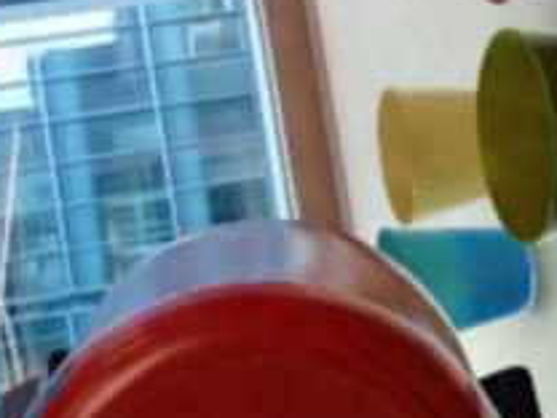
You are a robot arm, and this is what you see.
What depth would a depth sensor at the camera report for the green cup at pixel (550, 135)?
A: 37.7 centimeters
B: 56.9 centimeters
A
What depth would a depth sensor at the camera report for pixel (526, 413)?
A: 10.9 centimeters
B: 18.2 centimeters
B
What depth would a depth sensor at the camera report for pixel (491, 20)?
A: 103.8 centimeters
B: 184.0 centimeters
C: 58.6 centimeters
C
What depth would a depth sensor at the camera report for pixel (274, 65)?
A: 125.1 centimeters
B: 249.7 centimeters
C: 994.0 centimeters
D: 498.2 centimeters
A
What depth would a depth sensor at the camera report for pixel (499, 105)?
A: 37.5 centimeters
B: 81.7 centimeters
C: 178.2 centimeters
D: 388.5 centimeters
A
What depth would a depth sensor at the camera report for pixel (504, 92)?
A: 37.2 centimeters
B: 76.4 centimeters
A
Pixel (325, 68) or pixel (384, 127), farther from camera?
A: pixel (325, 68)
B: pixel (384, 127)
A
